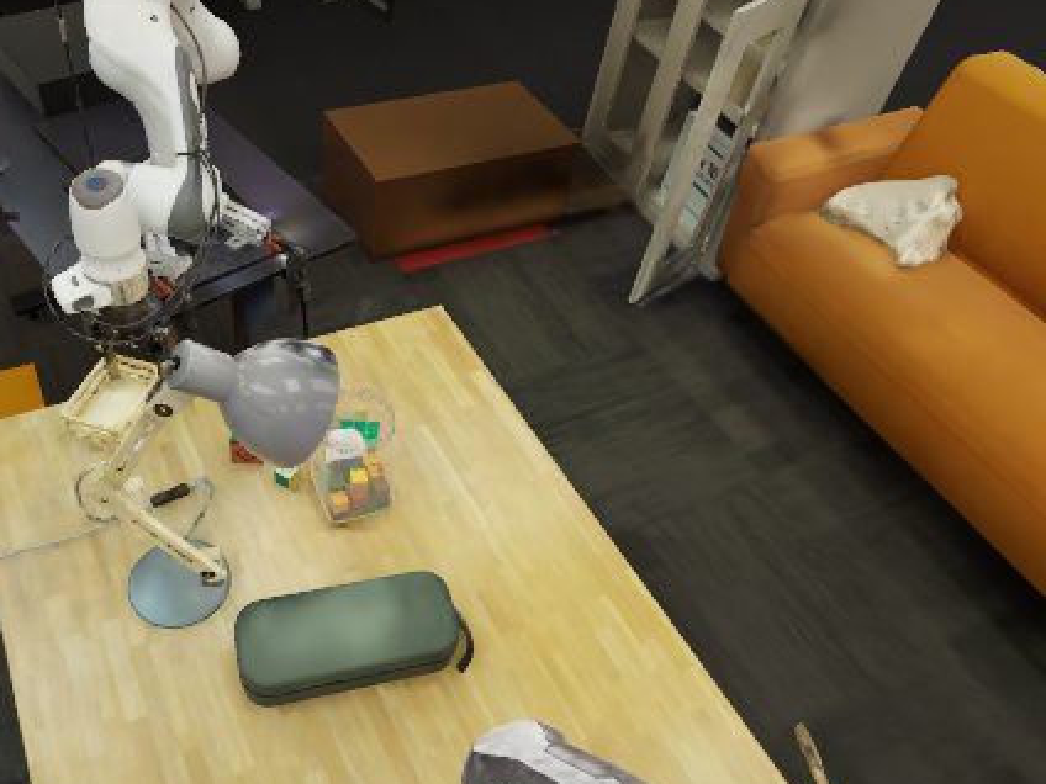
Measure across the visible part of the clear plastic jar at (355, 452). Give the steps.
True size ≈ 20.5 cm
Opposite edges: (355, 390), (355, 517)
Apparent size = 517 − 390 = 127 px
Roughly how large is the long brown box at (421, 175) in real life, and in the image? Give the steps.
True size ≈ 92.7 cm
Opposite edges: (323, 191), (579, 150)
Apparent size = √((579 − 323)² + (191 − 150)²) = 259 px
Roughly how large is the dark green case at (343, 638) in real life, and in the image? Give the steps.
True size ≈ 31.4 cm
Opposite edges: (237, 658), (463, 616)
Apparent size = √((463 − 237)² + (658 − 616)²) = 230 px
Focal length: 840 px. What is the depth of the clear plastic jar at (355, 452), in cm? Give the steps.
Distance = focal length × true size ÷ apparent size = 840 × 20.5 ÷ 127 = 135.6 cm
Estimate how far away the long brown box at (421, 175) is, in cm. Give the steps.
Distance = focal length × true size ÷ apparent size = 840 × 92.7 ÷ 259 = 300.6 cm
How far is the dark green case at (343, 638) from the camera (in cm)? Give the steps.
Distance = focal length × true size ÷ apparent size = 840 × 31.4 ÷ 230 = 114.7 cm
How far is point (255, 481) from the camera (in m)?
1.40
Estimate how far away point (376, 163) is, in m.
2.75
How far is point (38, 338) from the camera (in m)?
2.56
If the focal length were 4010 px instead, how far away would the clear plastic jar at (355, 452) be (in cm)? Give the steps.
Distance = focal length × true size ÷ apparent size = 4010 × 20.5 ÷ 127 = 647.3 cm
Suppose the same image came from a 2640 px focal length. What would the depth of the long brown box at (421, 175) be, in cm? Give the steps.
Distance = focal length × true size ÷ apparent size = 2640 × 92.7 ÷ 259 = 944.9 cm
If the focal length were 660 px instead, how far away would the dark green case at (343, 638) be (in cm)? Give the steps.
Distance = focal length × true size ÷ apparent size = 660 × 31.4 ÷ 230 = 90.1 cm
